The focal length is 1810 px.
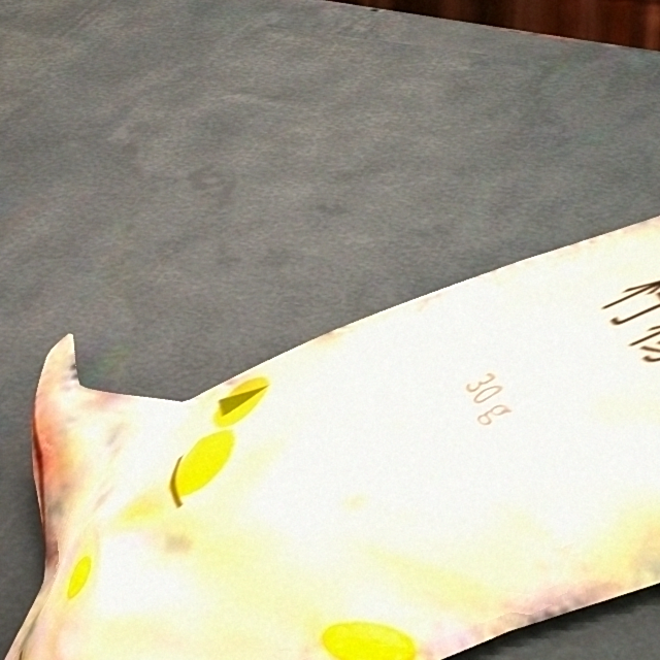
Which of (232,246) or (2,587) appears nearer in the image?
(2,587)

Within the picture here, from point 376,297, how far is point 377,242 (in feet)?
0.091

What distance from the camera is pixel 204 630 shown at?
1.189ft

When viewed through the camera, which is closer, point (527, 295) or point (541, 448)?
point (541, 448)

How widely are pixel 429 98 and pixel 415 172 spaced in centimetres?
4.7

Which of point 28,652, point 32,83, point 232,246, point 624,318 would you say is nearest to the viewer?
point 28,652

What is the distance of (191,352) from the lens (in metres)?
0.479

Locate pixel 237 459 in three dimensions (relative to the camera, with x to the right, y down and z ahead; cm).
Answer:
(-2.0, 2.7, 38.5)

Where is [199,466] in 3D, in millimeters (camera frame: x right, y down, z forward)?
(-28, 29, 384)

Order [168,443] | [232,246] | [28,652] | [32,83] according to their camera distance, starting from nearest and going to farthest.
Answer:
[28,652], [168,443], [232,246], [32,83]

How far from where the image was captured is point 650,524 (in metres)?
0.399

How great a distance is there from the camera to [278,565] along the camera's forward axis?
36.8 cm

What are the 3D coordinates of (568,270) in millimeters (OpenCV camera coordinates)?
(61, -15, 465)

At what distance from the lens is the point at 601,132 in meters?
0.567

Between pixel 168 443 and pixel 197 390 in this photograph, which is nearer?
pixel 168 443

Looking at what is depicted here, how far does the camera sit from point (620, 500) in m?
0.398

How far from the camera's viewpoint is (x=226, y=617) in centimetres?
36.4

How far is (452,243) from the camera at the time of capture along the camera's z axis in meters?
0.518

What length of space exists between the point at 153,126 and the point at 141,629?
0.831 ft

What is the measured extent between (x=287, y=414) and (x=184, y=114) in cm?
20.8

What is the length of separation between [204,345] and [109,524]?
0.369ft

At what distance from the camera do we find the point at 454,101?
58.6cm

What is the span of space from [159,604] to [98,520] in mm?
29
